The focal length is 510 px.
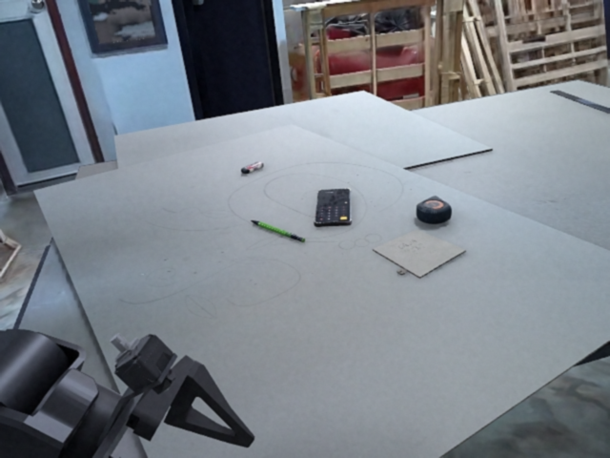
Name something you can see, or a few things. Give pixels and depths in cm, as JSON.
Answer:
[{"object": "long dark metal straightedge", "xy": [603, 108], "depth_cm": 157.4}, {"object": "light grey board", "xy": [366, 125], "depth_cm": 164.9}, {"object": "cardboard scrap", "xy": [425, 253], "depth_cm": 90.6}]

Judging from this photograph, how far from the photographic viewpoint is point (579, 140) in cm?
136.6

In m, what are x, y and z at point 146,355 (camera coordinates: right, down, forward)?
(-0.099, 0.079, 0.318)

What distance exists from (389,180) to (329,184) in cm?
14.3

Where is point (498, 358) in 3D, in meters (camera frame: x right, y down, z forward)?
(0.253, 0.168, 0.666)

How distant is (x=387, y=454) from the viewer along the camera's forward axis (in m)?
0.552

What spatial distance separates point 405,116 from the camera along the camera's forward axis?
1.697m

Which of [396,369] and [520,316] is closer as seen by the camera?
[396,369]

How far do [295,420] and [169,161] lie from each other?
1.049 m

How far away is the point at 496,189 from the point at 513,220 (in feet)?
0.579

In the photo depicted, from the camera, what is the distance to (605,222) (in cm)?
97.5

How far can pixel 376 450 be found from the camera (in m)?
0.557

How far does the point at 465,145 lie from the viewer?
1.401 m

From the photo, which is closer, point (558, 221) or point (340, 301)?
point (340, 301)

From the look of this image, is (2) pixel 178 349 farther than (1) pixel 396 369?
Yes

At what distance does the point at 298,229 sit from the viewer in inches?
40.82

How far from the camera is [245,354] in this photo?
28.14 inches

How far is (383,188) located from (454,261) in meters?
0.346
